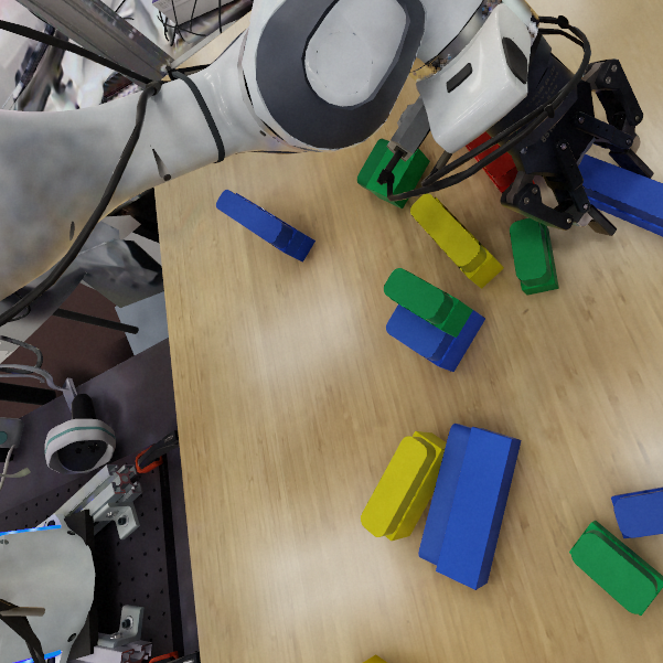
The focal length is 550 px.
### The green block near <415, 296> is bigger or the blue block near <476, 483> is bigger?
blue block

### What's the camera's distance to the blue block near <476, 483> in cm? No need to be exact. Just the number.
48

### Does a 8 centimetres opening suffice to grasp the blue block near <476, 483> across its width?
yes

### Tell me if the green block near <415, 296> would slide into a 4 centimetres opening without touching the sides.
yes

